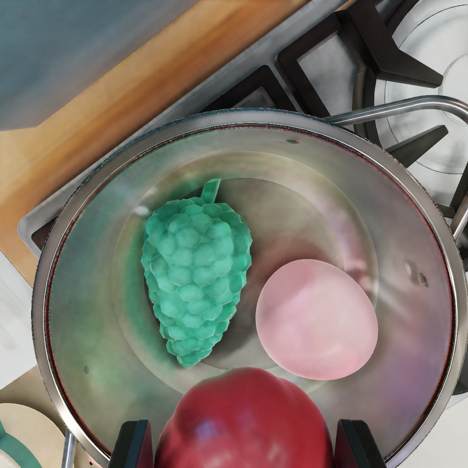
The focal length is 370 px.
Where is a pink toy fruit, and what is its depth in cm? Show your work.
Pixel: (295, 304)
Edges: (263, 286), (370, 357)
Apparent span = sqrt((370 - 263)^2 + (357 - 286)^2) = 128 px
Real span: about 4.5 cm
Distance from the camera = focal length * real span / apparent span = 370 * 4.5 / 128 = 13.0 cm
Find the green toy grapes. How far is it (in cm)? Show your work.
Pixel: (179, 269)
Edges: (149, 288), (251, 257)
Apparent span = sqrt((251 - 149)^2 + (288 - 257)^2) = 107 px
Real span: about 4.0 cm
Distance from the camera = focal length * real span / apparent span = 370 * 4.0 / 107 = 13.8 cm
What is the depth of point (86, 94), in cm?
18.6
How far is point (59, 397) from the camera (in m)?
0.112
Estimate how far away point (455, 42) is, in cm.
16.8
